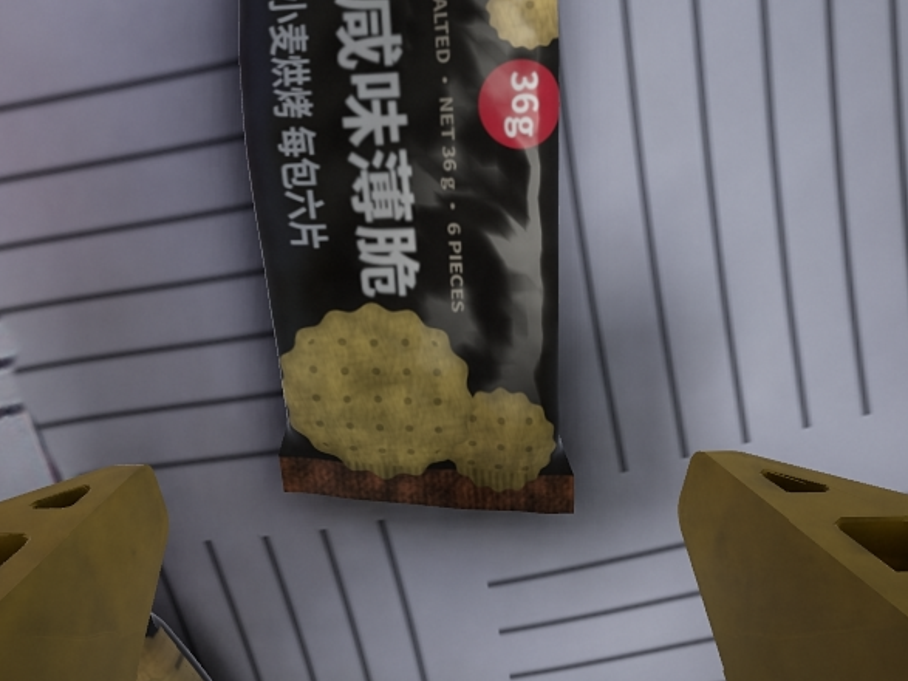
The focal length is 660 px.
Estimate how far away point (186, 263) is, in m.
0.13
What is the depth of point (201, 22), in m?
0.12
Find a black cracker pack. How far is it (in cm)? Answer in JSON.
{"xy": [443, 330], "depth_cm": 11.9}
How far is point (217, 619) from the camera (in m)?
0.15
